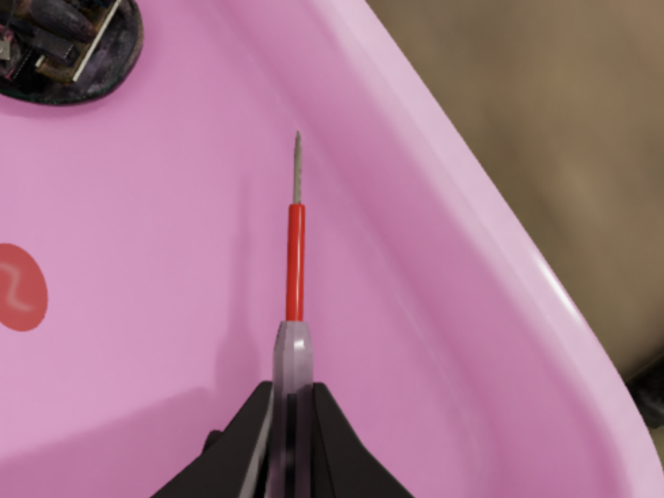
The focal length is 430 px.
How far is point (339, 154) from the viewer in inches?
5.45

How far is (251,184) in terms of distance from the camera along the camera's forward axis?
14.3cm

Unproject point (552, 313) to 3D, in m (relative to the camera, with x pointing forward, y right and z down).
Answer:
(0.107, 0.053, 0.016)

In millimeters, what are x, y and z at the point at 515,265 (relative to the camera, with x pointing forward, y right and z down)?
(108, 44, 4)

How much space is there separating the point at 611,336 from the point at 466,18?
0.396 ft

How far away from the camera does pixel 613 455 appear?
0.104m

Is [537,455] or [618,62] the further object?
[618,62]

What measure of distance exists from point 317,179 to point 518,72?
0.082 m

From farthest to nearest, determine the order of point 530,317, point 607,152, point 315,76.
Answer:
point 607,152
point 315,76
point 530,317

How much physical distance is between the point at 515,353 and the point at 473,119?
0.083 m

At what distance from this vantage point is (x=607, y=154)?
0.156m

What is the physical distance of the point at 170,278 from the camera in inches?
5.36

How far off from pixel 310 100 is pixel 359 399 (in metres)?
0.095

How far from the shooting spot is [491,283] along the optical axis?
0.375 feet

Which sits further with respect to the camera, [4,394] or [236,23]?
[236,23]

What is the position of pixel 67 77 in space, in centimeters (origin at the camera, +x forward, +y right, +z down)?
(13.1, -8.3, -5.4)

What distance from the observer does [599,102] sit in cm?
16.0

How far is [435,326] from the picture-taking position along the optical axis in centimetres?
13.5

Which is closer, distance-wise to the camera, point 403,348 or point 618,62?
point 403,348

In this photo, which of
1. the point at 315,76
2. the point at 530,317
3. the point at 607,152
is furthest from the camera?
the point at 607,152

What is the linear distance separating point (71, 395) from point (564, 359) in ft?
0.457

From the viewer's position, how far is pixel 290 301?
0.114 meters
